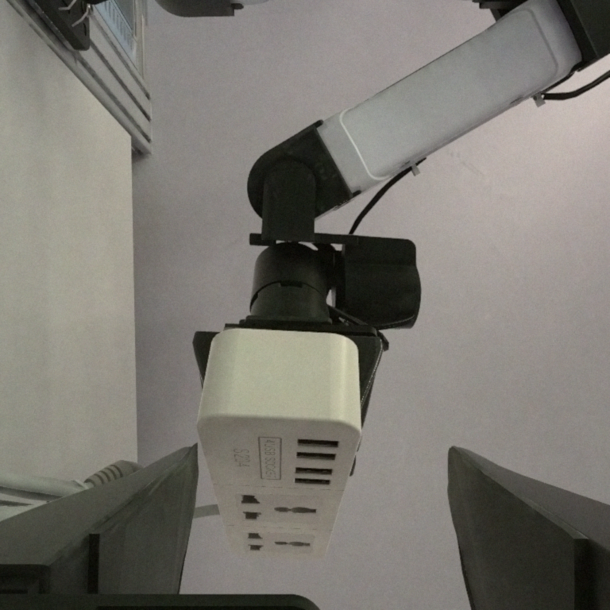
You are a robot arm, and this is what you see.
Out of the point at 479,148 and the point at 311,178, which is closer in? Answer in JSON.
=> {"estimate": "point at 311,178"}
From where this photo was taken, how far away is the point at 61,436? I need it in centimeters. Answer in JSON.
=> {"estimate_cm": 40.3}
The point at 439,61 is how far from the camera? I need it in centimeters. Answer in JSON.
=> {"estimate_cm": 34.2}
